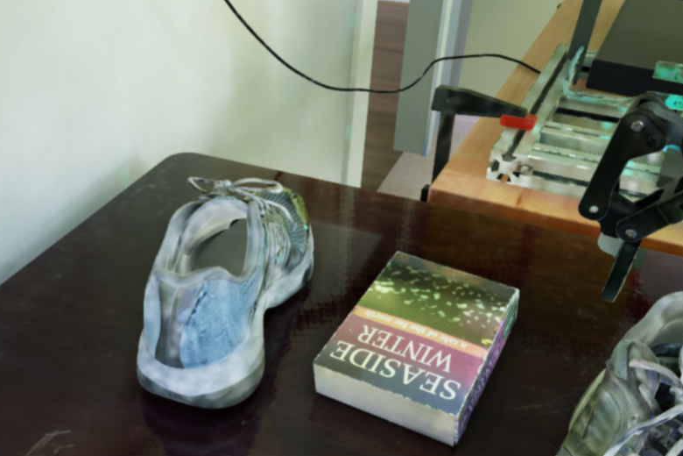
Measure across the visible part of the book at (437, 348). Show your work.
Physical size ≈ 11.4 cm
Edges: (349, 313), (492, 370)
Apparent size = √((492 − 349)² + (370 − 313)²) = 154 px
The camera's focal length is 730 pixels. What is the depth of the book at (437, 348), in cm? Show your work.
Distance from the camera = focal length × physical size ÷ apparent size = 730 × 11.4 ÷ 154 = 54.0 cm
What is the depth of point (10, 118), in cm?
67.5
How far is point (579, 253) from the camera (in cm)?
69.1
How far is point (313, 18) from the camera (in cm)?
132.0
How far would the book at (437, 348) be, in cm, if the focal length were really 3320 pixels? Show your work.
Distance from the camera = focal length × physical size ÷ apparent size = 3320 × 11.4 ÷ 154 = 245.8 cm
